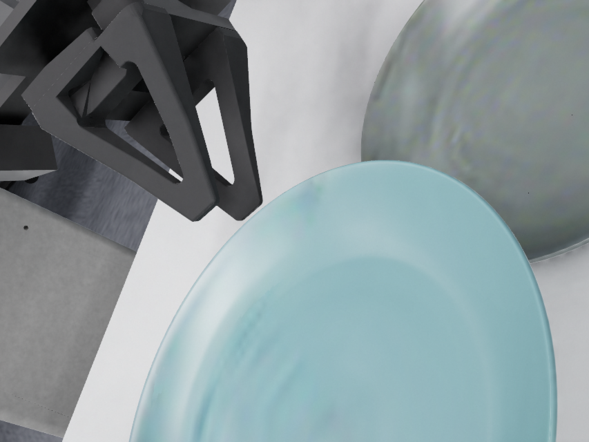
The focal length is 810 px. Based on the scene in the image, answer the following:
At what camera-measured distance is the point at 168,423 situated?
12.42 inches

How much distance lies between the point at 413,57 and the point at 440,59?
0.014 metres

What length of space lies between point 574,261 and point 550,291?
0.048 feet

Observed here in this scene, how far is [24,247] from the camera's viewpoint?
0.706m

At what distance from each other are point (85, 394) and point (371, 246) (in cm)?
33.1

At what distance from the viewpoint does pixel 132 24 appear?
0.970 feet

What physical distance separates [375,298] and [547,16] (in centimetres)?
18.0

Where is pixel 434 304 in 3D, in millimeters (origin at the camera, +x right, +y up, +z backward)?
(43, -26, -251)

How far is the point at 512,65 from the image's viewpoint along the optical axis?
377 millimetres

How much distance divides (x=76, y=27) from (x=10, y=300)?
42.5 cm

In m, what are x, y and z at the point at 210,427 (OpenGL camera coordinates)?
(-0.032, -0.078, -0.306)

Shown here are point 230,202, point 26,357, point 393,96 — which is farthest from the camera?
point 26,357

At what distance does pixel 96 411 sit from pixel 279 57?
0.859 feet

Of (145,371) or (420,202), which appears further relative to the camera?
(145,371)

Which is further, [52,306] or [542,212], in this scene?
[52,306]

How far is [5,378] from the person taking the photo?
2.273ft

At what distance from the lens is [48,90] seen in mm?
316

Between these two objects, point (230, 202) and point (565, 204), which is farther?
point (230, 202)

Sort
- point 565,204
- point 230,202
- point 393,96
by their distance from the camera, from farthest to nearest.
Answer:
1. point 393,96
2. point 230,202
3. point 565,204

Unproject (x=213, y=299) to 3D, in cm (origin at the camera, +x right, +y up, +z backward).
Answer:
(-3.2, -3.1, -32.3)

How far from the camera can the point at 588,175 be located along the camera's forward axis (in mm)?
322

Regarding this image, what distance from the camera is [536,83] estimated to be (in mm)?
362

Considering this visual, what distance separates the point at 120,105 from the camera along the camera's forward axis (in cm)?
36.0
